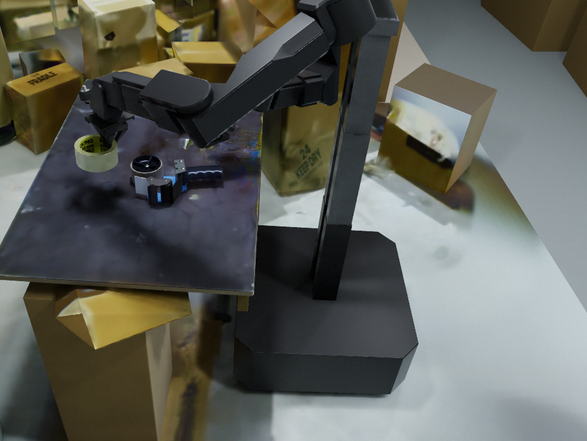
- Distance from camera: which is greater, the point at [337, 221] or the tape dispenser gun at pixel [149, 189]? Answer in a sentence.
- Looking at the point at [337, 221] and the tape dispenser gun at pixel [149, 189], the one further back is the point at [337, 221].
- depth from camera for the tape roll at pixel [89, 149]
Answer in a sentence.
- The tape roll at pixel [89, 149] lies at roughly 1.46 m from the camera.
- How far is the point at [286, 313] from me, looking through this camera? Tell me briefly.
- The camera depth at the point at [286, 313] is 1.95 m.
